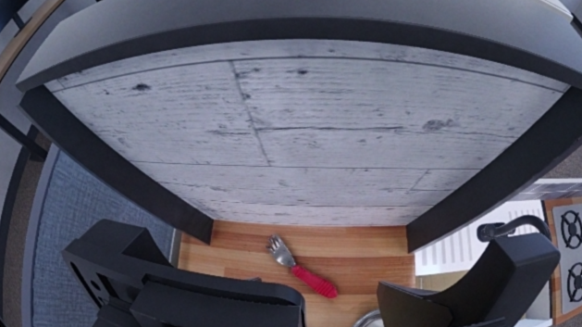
From the jaws, how far left or right is the spot at pixel x=245, y=234 (inches)?
Left: 5 inches.
which way to nudge the arm for the spot at pixel x=423, y=237, left or right
Right.
How much should the end effector move right or left, up or down, and forward or back to get to the fork @ x=328, y=288 (inches)?
Right: 0 inches, then down: 7 inches, then forward: 6 inches.
Teleop check — nudging the hand 10 inches forward, would it still be short of the spot at pixel x=423, y=237? Yes or no?
No.
